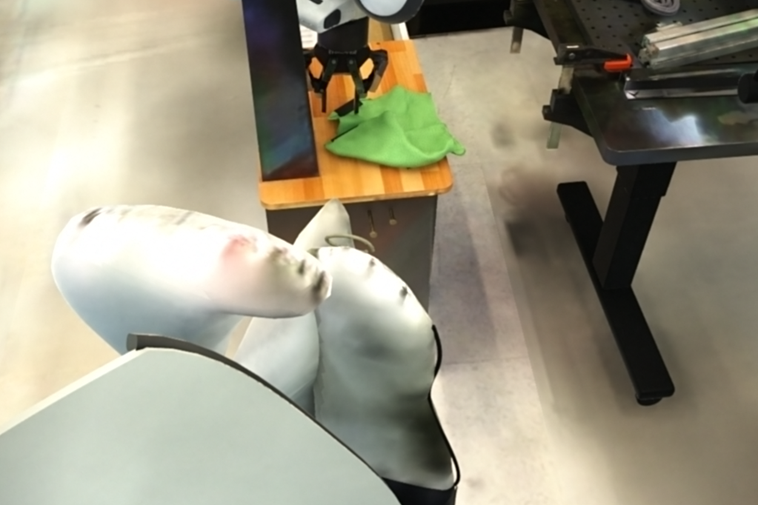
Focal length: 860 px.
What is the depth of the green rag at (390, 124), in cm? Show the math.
Real size ≈ 20.0 cm
Endpoints: (329, 116), (450, 133)
Apparent size = √((450 − 329)² + (133 − 116)²) = 122 px
Distance from the camera = focal length × real size ÷ apparent size = 860 × 20.0 ÷ 122 = 141.0 cm
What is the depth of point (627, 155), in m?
1.133
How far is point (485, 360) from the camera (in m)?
1.777
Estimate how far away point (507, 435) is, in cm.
166.0
